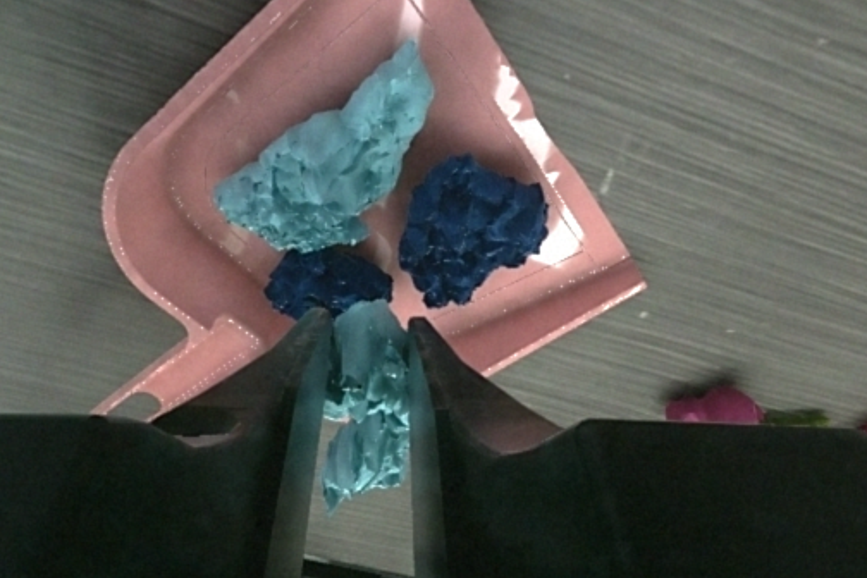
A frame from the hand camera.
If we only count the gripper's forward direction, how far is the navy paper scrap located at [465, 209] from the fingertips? approx. 26 millimetres
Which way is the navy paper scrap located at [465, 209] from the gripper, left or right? right
